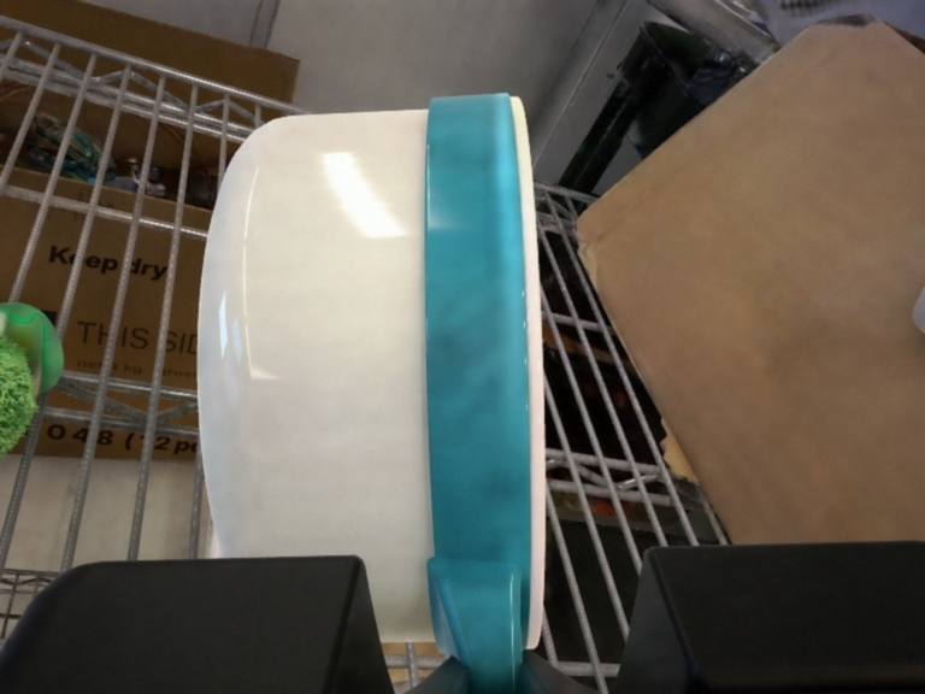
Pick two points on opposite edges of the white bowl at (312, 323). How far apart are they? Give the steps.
Real span: about 5.9 cm
Edges: (197, 399), (544, 392)
Span in the image = sqrt((544 - 197)^2 + (399 - 392)^2) = 347 px
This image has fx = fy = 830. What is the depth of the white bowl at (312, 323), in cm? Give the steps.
Distance from the camera = focal length * real span / span in the image = 830 * 5.9 / 347 = 14.1 cm
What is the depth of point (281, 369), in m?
0.138
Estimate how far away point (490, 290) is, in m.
0.137
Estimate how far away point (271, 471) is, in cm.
14.0
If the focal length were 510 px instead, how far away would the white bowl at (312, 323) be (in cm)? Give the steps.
Distance from the camera = focal length * real span / span in the image = 510 * 5.9 / 347 = 8.7 cm
